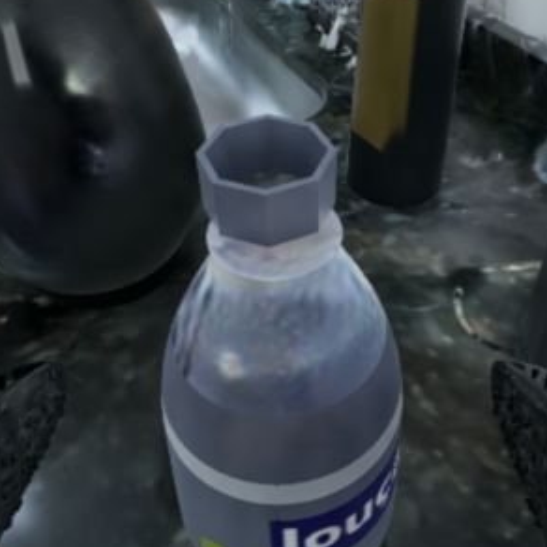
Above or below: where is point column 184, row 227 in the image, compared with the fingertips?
above
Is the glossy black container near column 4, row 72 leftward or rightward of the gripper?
left
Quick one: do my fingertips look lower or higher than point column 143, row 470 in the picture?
higher
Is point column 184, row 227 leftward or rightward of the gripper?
left
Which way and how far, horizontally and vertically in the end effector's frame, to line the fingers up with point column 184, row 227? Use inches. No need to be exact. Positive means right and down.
-3, 2
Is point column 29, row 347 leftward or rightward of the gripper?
left
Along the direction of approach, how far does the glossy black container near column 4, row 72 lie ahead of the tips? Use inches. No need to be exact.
5
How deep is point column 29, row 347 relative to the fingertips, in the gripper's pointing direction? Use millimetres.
170
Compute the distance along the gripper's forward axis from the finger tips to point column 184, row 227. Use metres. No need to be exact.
0.19
